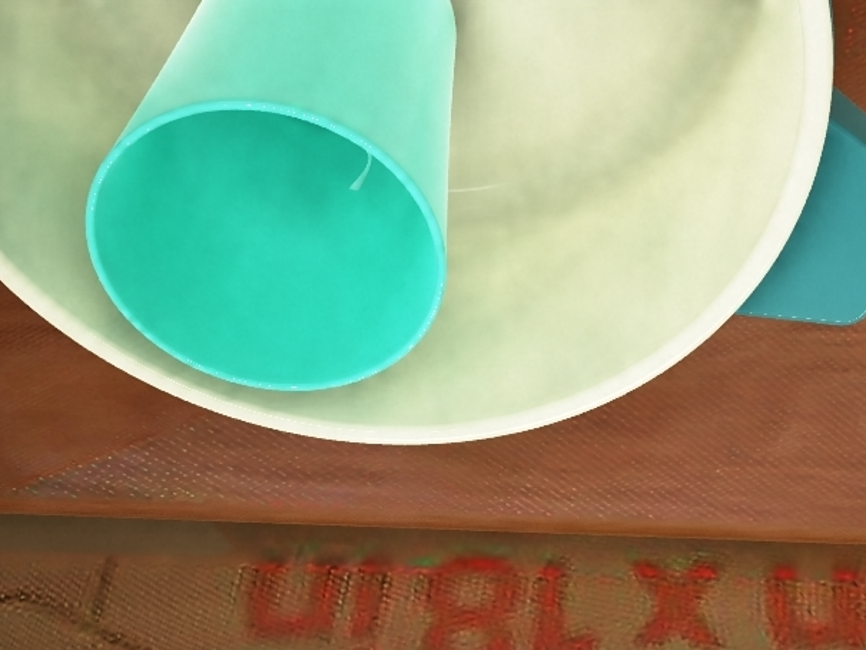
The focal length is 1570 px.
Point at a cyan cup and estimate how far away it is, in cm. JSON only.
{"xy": [332, 235], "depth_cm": 24.8}
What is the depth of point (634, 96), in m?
0.265
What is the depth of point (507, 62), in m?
0.262
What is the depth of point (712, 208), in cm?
23.9
